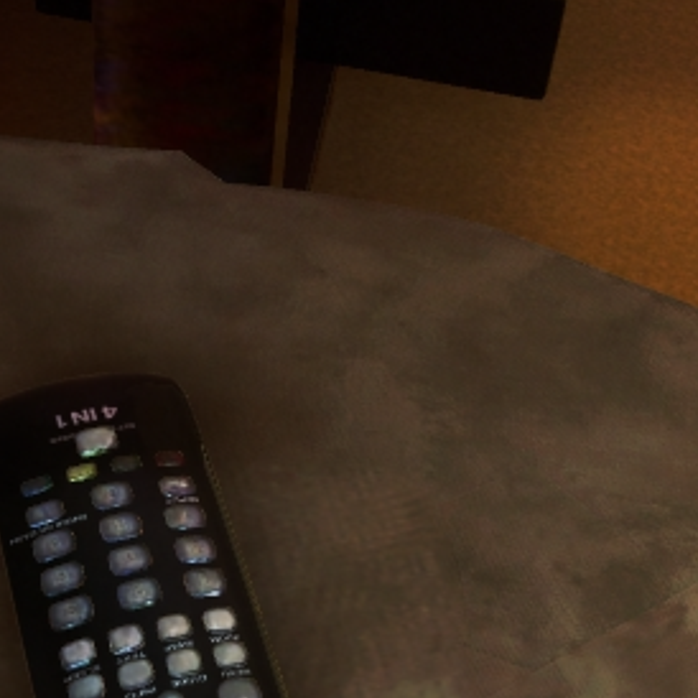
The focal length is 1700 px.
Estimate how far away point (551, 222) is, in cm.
131.2
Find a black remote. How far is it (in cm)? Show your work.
Position in the image: (138, 589)
Edge pixels: (28, 672), (259, 614)
Size in pixels = √((259 − 28)² + (672 − 614)²) = 238 px
True size ≈ 4.8 cm
Distance from the camera = focal length × true size ÷ size in pixels = 1700 × 4.8 ÷ 238 = 34.3 cm
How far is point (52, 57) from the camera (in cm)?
133.2
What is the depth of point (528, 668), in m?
0.387
